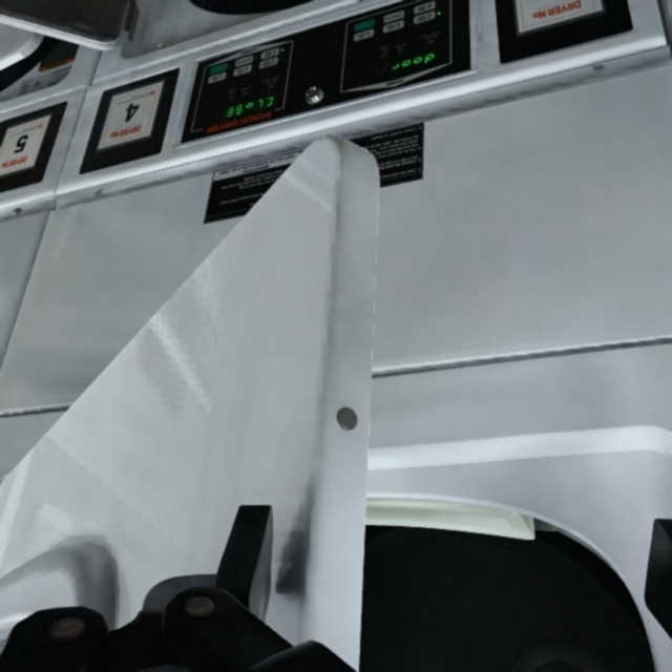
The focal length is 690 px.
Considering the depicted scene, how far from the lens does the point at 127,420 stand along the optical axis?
31.3cm

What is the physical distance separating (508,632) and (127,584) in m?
0.91

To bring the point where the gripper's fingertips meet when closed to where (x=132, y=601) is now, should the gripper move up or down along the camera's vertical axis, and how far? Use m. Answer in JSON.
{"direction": "down", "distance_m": 0.043}

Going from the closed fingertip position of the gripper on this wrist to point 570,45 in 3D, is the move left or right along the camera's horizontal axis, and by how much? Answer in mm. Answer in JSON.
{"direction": "right", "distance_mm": 190}

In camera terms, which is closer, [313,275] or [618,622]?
[313,275]

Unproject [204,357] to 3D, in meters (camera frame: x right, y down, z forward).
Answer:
(-0.047, 0.008, 0.247)

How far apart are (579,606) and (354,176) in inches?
38.25

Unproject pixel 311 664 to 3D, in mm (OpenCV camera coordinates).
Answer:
(-3, 42, 88)

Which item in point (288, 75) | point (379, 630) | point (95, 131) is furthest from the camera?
point (379, 630)

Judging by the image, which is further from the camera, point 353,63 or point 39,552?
point 353,63

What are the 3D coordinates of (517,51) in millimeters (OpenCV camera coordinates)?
(173, -272, 657)

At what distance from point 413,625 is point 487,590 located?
0.13 m

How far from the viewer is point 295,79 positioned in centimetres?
76.2

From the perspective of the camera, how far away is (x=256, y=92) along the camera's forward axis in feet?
2.55

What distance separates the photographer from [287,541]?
15.6 centimetres

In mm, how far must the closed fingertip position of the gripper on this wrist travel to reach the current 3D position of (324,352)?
52

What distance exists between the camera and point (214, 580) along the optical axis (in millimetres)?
126

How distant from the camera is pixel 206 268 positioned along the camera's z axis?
28.0 cm

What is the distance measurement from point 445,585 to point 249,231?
0.95m

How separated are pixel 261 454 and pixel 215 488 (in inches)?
1.12

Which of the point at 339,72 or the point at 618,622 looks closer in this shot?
the point at 339,72

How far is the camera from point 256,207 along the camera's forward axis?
24.8cm

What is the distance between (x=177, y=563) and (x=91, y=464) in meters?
0.16

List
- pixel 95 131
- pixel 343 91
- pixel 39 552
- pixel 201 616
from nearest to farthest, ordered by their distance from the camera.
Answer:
pixel 201 616
pixel 39 552
pixel 343 91
pixel 95 131

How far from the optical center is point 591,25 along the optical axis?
25.11 inches

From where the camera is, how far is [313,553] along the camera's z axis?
0.481 feet

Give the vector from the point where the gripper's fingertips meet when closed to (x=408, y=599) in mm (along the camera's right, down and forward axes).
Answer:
(88, 369, 919)
